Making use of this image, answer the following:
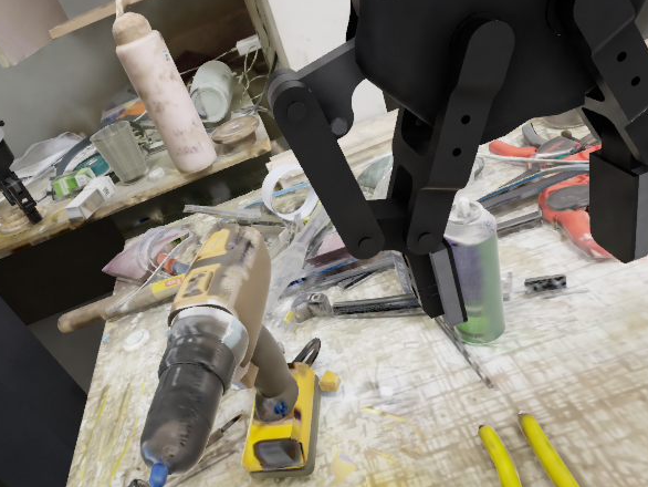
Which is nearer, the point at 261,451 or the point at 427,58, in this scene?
the point at 427,58

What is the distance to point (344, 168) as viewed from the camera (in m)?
0.140

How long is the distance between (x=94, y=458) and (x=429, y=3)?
55.6cm

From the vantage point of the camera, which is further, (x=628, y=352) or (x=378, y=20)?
(x=628, y=352)

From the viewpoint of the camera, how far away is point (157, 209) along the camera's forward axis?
0.936m

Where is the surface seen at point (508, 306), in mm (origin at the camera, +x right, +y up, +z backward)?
(191, -66, -526)

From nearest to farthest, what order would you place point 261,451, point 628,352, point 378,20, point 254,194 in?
point 378,20 < point 261,451 < point 628,352 < point 254,194

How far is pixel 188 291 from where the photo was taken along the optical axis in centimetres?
33.5

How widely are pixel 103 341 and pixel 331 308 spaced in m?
0.342

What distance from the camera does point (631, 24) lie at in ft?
0.429

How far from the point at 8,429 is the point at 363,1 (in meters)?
0.910

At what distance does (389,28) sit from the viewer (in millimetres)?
125

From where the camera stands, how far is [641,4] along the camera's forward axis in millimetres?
136

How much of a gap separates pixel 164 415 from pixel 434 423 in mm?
264

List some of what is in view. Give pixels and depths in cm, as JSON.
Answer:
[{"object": "yellow handled pliers", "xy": [557, 473], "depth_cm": 36.6}, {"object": "white tape roll", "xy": [283, 167], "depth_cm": 75.7}, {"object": "cordless drill", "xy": [222, 270], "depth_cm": 34.6}]

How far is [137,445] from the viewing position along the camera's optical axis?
50.8 centimetres

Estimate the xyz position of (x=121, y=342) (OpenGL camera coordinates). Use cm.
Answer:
(-28.5, -13.9, -66.3)

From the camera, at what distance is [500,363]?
471 millimetres
